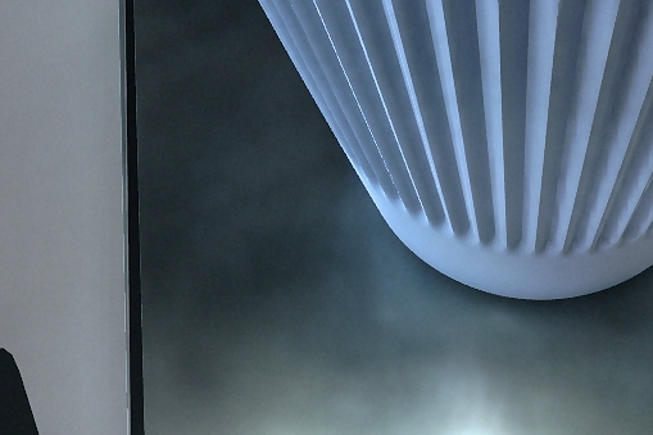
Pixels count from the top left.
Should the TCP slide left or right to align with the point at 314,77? Left.
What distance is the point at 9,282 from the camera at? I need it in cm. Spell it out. Twenty-one centimetres.
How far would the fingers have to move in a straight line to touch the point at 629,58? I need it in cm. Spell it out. Two centimetres.
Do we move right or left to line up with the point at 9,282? Left.
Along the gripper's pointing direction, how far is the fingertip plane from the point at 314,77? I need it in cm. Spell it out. Three centimetres.
